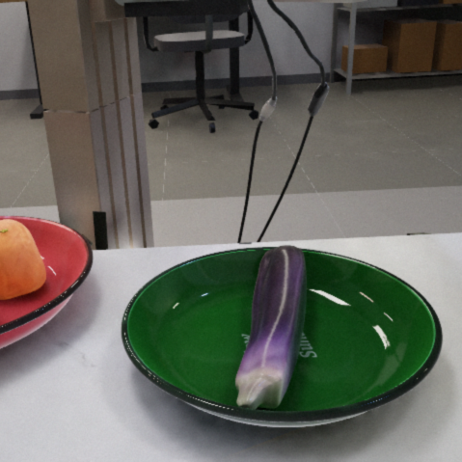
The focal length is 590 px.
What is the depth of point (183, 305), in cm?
49.2
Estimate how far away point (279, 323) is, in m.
0.40
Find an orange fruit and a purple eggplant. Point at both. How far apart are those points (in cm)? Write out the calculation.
Orange fruit: pixel (13, 265), depth ≈ 51.0 cm
Purple eggplant: pixel (275, 312), depth ≈ 41.2 cm
Difference across the image ≈ 21.3 cm
Depth difference = 51.0 − 41.2 = 9.8 cm
Distance = √(difference across the image² + depth difference²) = √(21.3² + 9.8²) = 23.4 cm
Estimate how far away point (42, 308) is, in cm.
44.2
